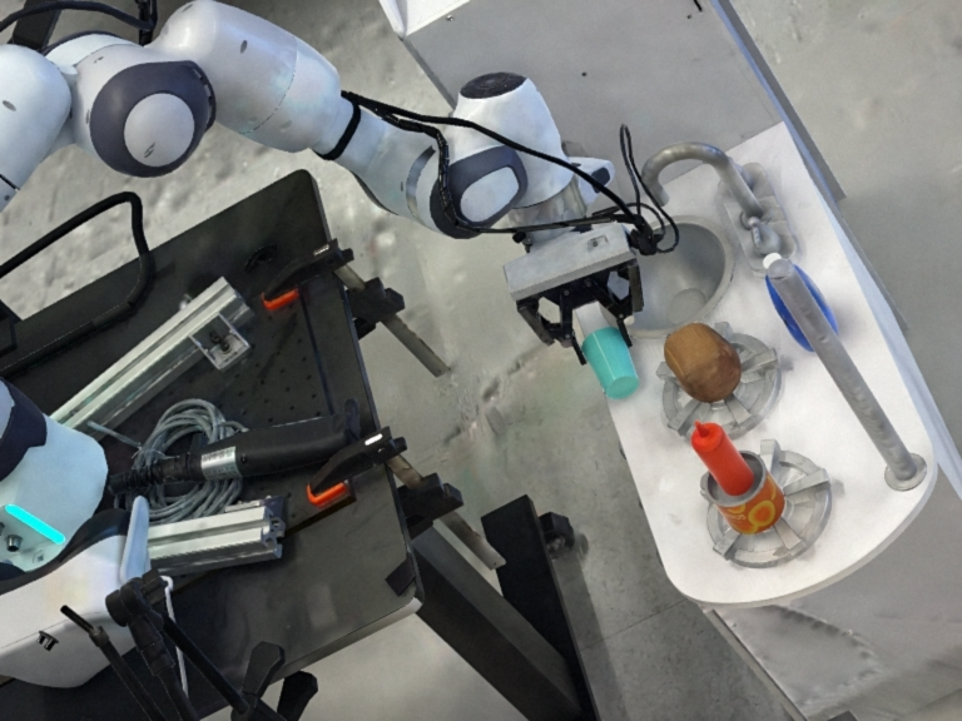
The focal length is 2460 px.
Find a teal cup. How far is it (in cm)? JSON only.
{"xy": [604, 343], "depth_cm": 266.8}
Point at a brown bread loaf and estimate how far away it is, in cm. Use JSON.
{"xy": [707, 353], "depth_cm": 253.5}
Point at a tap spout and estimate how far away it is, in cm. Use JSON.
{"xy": [703, 150], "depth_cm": 260.8}
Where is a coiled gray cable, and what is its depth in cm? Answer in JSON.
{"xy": [165, 428], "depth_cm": 247.2}
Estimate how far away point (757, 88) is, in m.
2.738
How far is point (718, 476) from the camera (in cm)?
241.8
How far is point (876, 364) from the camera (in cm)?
254.3
